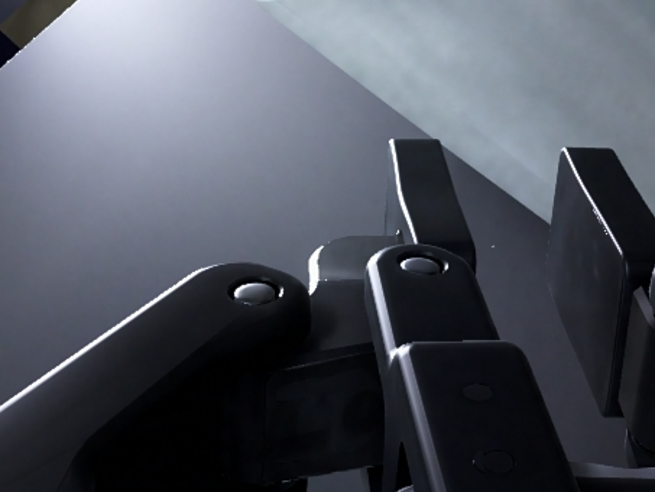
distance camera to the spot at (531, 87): 10.3 inches
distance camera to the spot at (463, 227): 5.6 inches
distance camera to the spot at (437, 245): 5.4 inches
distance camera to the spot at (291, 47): 20.2 inches
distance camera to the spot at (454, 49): 10.0 inches
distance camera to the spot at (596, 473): 4.0 inches
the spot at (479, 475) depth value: 3.6 inches
